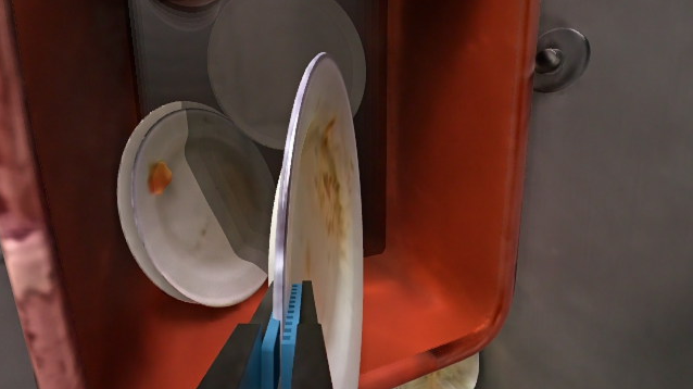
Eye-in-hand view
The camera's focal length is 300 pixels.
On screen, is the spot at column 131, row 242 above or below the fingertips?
above
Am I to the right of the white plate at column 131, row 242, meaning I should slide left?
yes
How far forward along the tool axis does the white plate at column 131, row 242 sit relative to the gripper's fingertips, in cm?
16.0 centimeters
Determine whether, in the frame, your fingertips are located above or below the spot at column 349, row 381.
above
